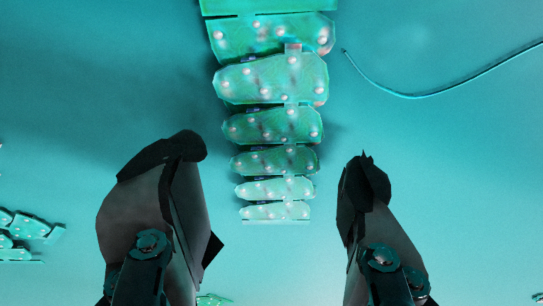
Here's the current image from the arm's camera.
[request] Please report the distance between the lens and the surface at (x=472, y=257).
A. 22.5 cm
B. 10.7 cm
C. 2.4 cm
D. 5.1 cm
[reply] A
[request] Give the 3D distance separating the surface at (x=173, y=299) and the green circuit board panel near (x=277, y=76).
A. 7.3 cm
B. 13.7 cm
[reply] A
[request] distance camera the green circuit board panel near (x=277, y=76)
A. 4.9 cm
B. 9.6 cm
[reply] B
[request] how far the surface at (x=81, y=197) from the thin wire near (x=360, y=73)
A. 8.6 cm
B. 30.4 cm
C. 16.2 cm
D. 57.2 cm
[reply] C
[request] What is the depth value of the thin wire near (x=360, y=73)?
A. 48.2 cm
B. 4.8 cm
C. 10.3 cm
D. 22.3 cm
[reply] C
[request] From where this photo was taken, how far away is the surface at (x=81, y=197)?
A. 16.9 cm
B. 24.4 cm
[reply] A
[request] Estimate how far from the lens the surface at (x=216, y=265) is.
A. 47.4 cm
B. 6.4 cm
C. 24.3 cm
D. 12.4 cm
[reply] C
[request] How far away does the surface at (x=173, y=299) sit from the point where this was shot?
A. 8.5 cm
B. 4.0 cm
C. 18.1 cm
D. 1.9 cm
[reply] A
